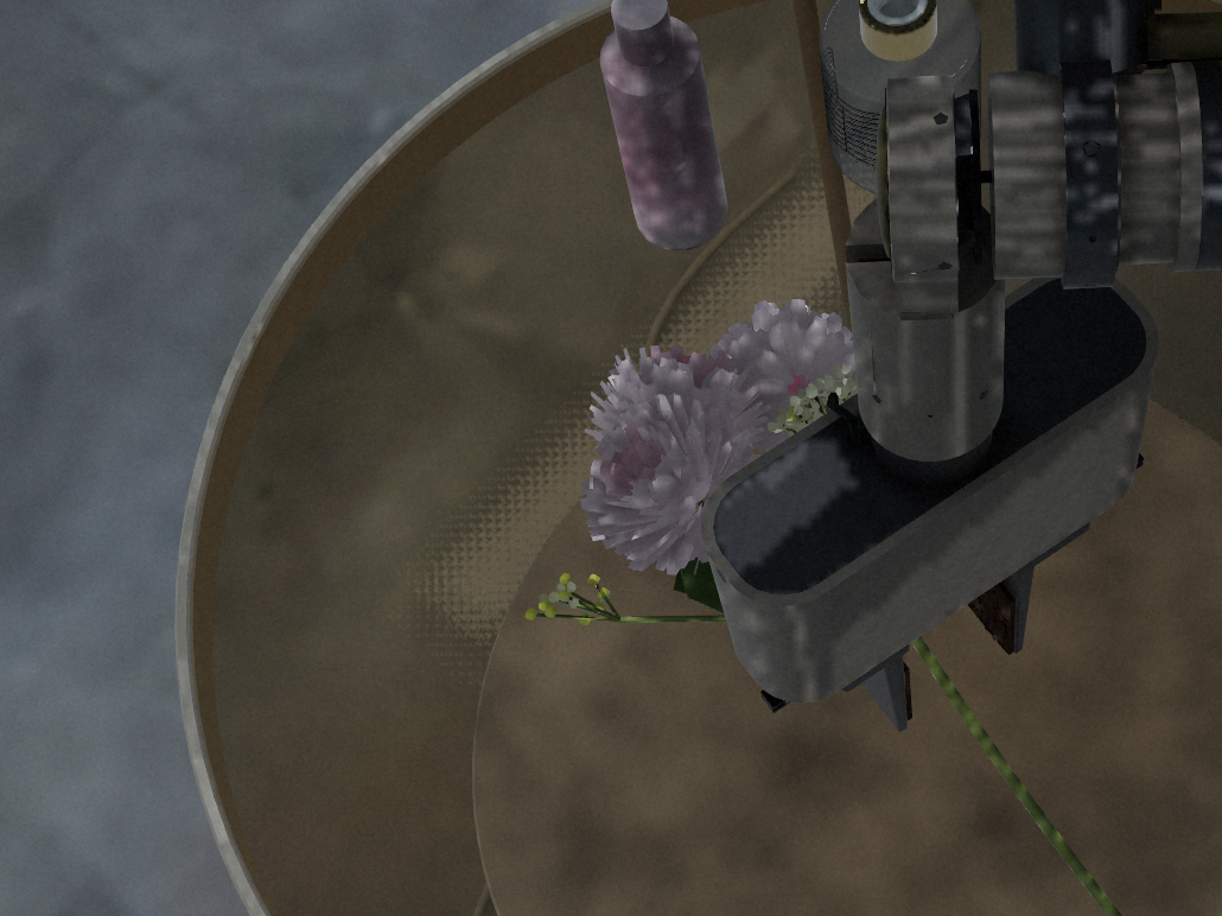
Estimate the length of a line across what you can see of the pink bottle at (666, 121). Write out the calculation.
Actual span ≈ 4.0 cm
Opposite edges: (615, 131), (711, 114)
Apparent span = sqrt((711 - 615)^2 + (131 - 114)^2) = 97 px
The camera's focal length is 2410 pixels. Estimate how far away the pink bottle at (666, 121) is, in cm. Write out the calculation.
Depth = focal length * actual span / apparent span = 2410 * 4.0 / 97 = 99.4 cm
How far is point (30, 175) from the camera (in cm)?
168.9
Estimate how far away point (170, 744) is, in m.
1.494
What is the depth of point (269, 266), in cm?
163.5
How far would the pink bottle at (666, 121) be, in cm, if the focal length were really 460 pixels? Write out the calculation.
Depth = focal length * actual span / apparent span = 460 * 4.0 / 97 = 19.0 cm
